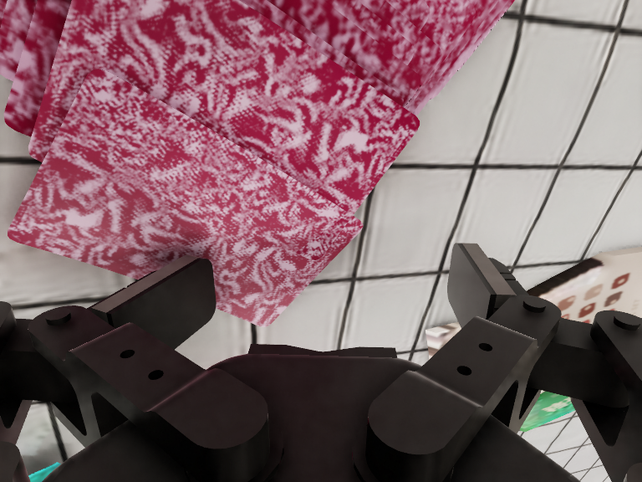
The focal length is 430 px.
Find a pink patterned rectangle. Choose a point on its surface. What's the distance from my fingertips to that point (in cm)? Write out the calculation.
Where the fingertips would meet: at (327, 257), depth: about 15.6 cm
Pink patterned rectangle: at (147, 206), depth: about 12.3 cm
Forward = object depth - fingertip depth = 12.3 - 15.6 = -3.3 cm
Right of the fingertips: about -5.2 cm
Down from the fingertips: about -1.6 cm
Straight-line distance = sqrt(forward^2 + right^2 + down^2) = sqrt((-3.3)^2 + (-5.2)^2 + (-1.6)^2) = 6.4 cm
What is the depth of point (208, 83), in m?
0.108
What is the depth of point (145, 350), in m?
0.079
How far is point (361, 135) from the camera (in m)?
0.125
